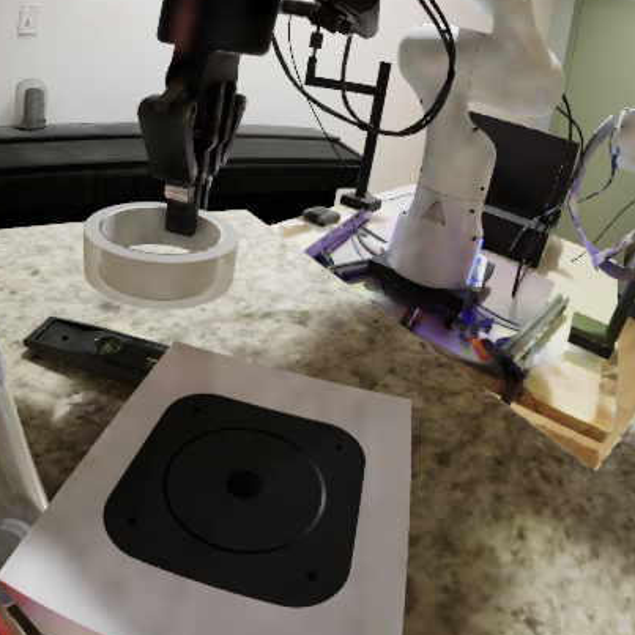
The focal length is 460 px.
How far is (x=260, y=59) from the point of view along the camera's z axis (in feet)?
5.43

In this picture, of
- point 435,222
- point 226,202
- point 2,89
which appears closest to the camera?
point 435,222

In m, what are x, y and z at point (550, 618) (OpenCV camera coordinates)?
(0.127, 0.171, 0.195)

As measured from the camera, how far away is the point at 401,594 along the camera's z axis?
145 millimetres

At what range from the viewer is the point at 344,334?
417 millimetres

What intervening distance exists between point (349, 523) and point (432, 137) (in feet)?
1.90

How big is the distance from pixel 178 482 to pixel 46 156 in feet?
4.20

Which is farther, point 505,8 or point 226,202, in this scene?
point 226,202

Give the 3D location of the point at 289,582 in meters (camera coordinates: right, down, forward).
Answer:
(-0.009, 0.094, 0.144)

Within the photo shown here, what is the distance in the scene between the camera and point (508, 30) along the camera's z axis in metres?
0.49

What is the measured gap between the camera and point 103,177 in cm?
116.8

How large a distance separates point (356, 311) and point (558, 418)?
33.6cm

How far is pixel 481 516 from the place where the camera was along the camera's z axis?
25.9 cm

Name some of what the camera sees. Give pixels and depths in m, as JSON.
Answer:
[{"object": "black bar", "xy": [74, 352], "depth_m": 0.298}, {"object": "clear dome", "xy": [30, 92], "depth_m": 1.129}]

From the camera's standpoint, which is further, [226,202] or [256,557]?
[226,202]

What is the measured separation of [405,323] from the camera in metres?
0.60

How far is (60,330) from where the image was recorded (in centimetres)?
32.3
